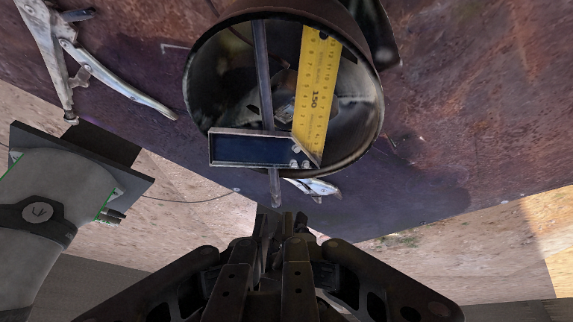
Prompt: the locking pliers @ (315, 189) less than 0.2 meters from the end effector fingertips
Reply YES or NO.
Response: NO.

Prompt: How far must you still advance to be level with the open locking pliers @ (51, 19) (m)?
Response: 0.121 meters more.

Prompt: vertical distance from gripper axis to the open locking pliers @ (51, 19) (end-effector frame) (m)?
Response: About 0.179 meters up.

Prompt: What's the camera depth reading for the surface at (212, 102) (m)?
Response: I'd estimate 0.246 meters.

Prompt: to point at the blue-grey metal rod @ (259, 54) how must the gripper move in left right and up down
[m]
Response: Translate 0.017 meters to the left and 0.132 meters up.

